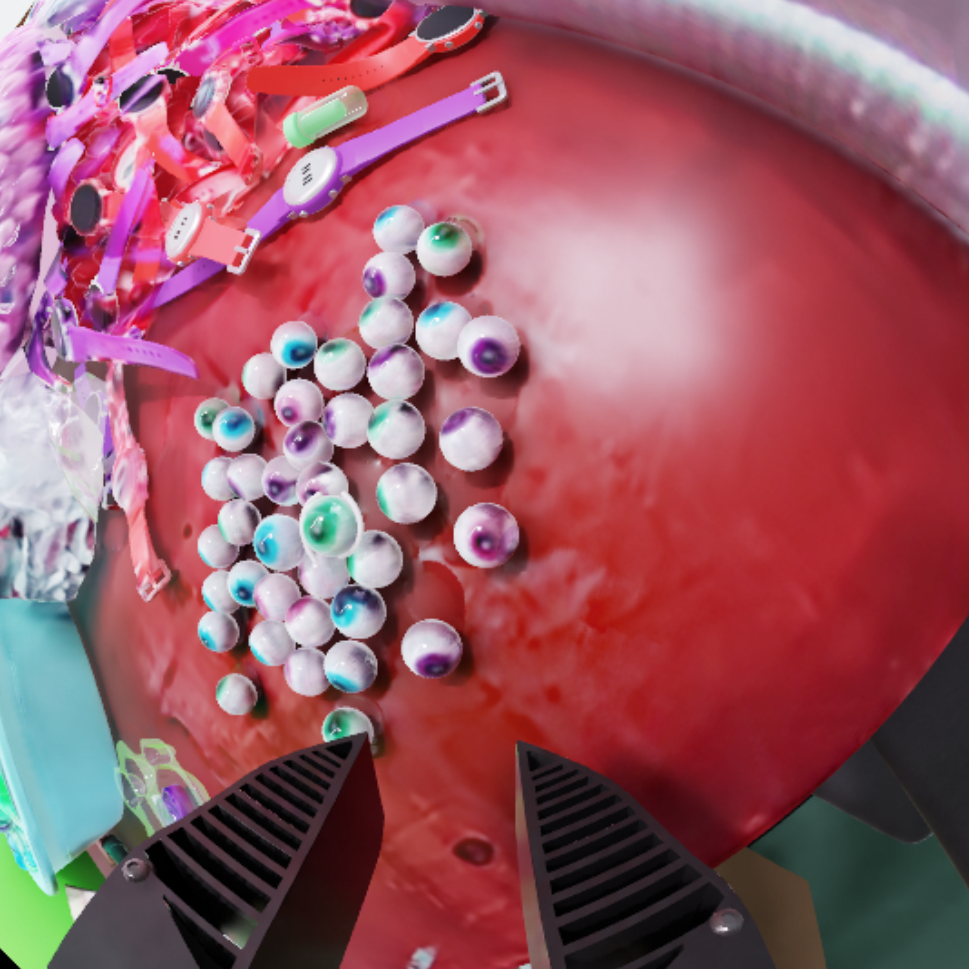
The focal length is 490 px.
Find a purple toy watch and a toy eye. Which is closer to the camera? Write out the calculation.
Purple toy watch: pixel (307, 176), depth ≈ 18.2 cm
Toy eye: pixel (474, 539), depth ≈ 12.8 cm
Comparison: 12.8 < 18.2
Answer: toy eye
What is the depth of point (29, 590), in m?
0.21
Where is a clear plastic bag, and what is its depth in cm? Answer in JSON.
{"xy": [33, 489], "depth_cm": 19.6}
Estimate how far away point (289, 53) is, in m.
0.22
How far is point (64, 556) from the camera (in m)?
0.23
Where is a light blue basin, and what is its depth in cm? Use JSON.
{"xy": [66, 741], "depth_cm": 19.0}
